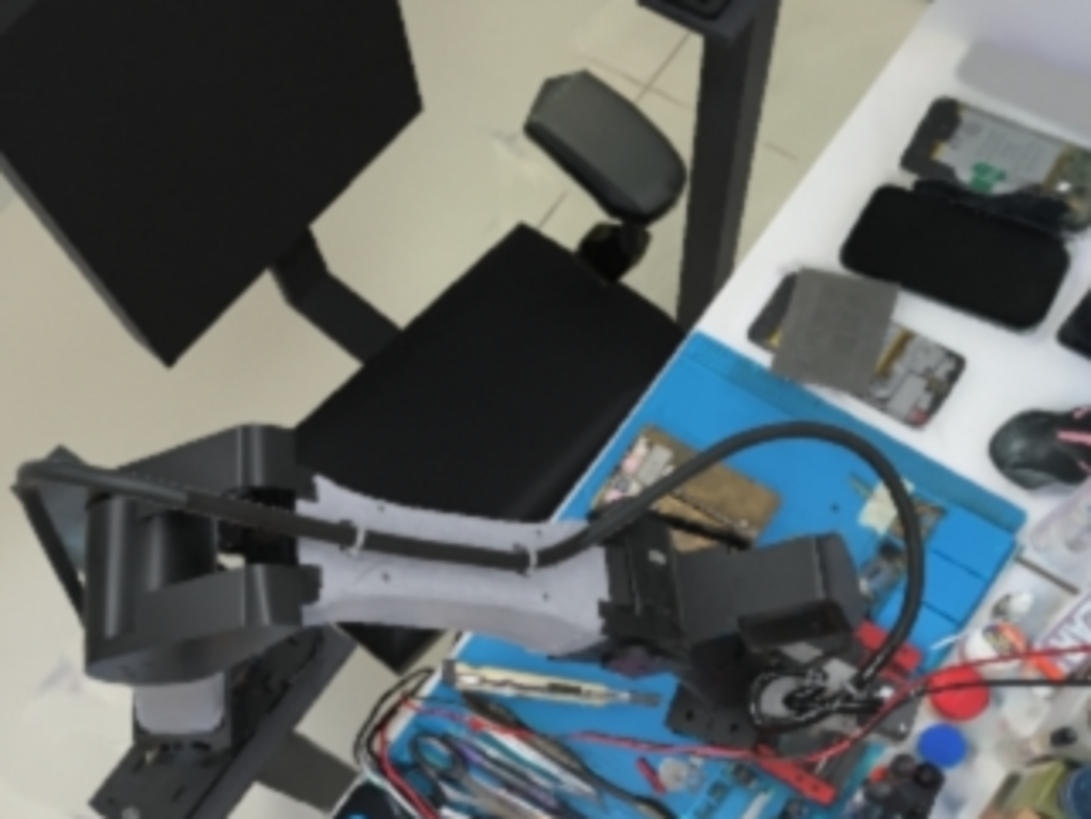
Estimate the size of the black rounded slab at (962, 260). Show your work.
Physical size ≈ 16.0 cm
Edges: (853, 224), (1056, 292)
Apparent size = √((1056 − 853)² + (292 − 224)²) = 214 px
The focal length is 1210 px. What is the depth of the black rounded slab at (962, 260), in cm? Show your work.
Depth = focal length × physical size / apparent size = 1210 × 16.0 / 214 = 90.5 cm
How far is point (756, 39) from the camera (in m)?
1.152
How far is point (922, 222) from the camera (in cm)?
95.7
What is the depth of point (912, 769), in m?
0.743
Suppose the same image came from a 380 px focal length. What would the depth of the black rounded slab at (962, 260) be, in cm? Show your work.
Depth = focal length × physical size / apparent size = 380 × 16.0 / 214 = 28.4 cm
